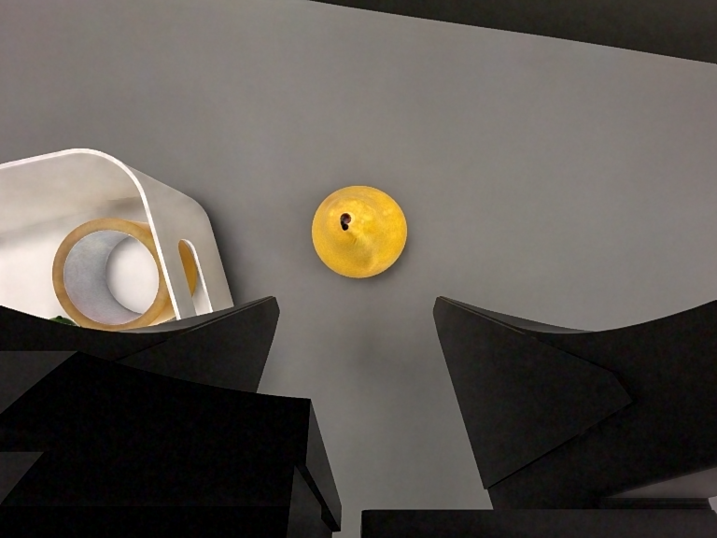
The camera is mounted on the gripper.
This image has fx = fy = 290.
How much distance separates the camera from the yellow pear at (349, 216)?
178 mm
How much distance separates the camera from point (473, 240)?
272 mm
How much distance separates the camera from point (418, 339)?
277 mm
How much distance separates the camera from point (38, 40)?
257 mm
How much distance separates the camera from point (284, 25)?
258 mm
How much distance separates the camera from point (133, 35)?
258 mm
